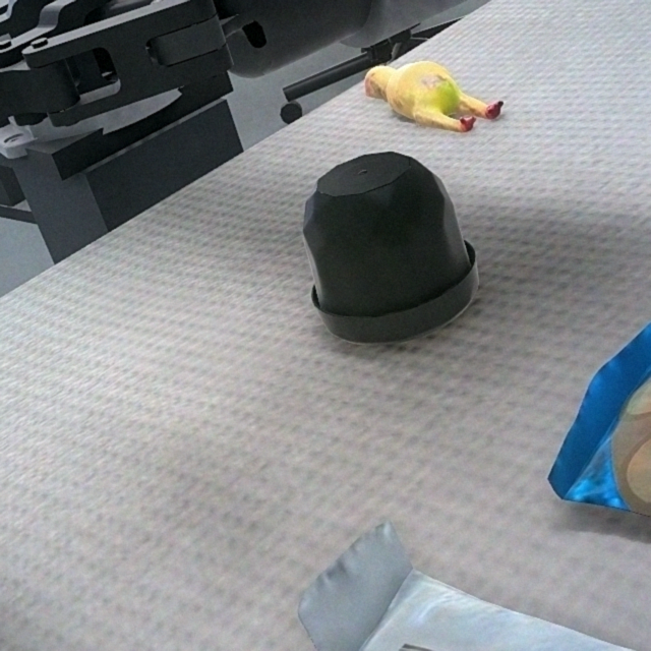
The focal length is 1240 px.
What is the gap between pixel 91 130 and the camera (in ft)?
3.144

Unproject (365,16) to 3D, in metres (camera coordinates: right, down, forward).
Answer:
(0.014, -0.111, 0.446)

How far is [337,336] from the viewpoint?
0.592 metres

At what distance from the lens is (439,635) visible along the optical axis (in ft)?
1.267

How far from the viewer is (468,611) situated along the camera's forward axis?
1.292ft

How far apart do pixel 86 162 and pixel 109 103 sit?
59.1cm

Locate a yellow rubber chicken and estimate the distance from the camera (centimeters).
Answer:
(433, 90), 81.0 centimeters

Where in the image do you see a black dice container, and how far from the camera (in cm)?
(409,328), 57.1 cm

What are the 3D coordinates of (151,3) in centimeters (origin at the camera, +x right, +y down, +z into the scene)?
(-5.4, -9.9, 38.1)

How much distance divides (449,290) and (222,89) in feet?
1.646

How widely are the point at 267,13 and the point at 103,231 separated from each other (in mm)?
583

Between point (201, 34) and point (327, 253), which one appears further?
point (327, 253)

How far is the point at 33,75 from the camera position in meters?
0.373

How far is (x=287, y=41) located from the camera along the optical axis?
42.9cm

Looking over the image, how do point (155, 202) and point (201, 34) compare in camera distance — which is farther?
point (155, 202)

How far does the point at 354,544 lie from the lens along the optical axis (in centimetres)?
41.5

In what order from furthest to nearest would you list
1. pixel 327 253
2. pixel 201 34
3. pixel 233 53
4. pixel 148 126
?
1. pixel 148 126
2. pixel 327 253
3. pixel 233 53
4. pixel 201 34

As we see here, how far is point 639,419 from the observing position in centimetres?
44.1

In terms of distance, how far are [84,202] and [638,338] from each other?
0.595 m
